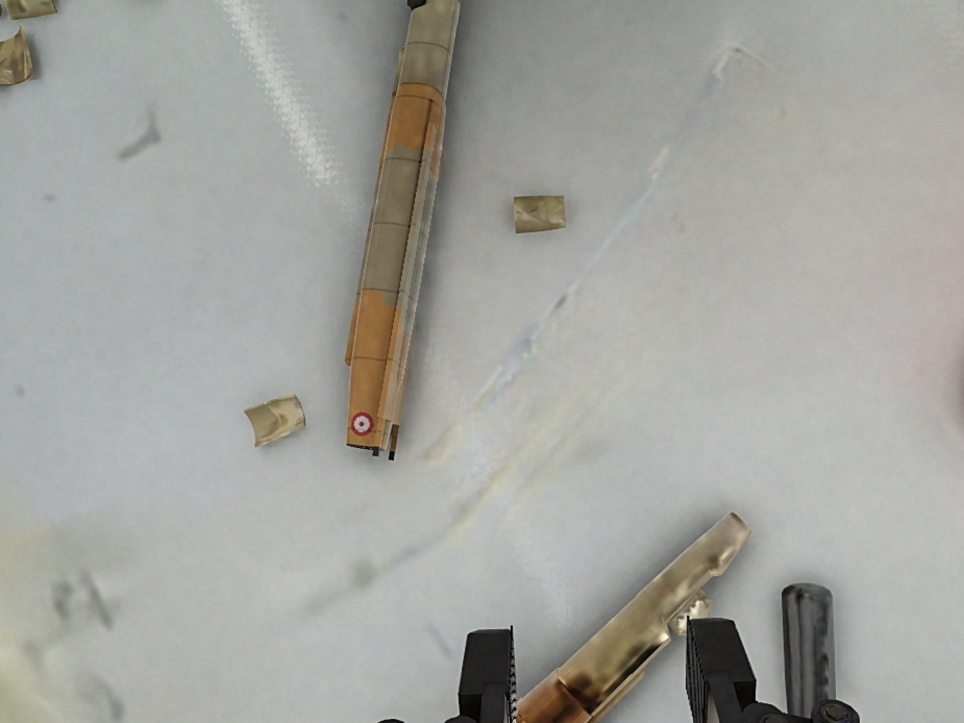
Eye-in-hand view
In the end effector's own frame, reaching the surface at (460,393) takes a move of 3.4 centimeters left, 1.5 centimeters up and 9.0 centimeters forward.
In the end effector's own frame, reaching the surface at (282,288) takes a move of 8.8 centimeters left, 4.1 centimeters up and 10.9 centimeters forward.
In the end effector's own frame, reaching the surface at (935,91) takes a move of 10.8 centimeters right, 9.6 centimeters up and 13.2 centimeters forward.
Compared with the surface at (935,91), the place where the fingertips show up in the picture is lower.
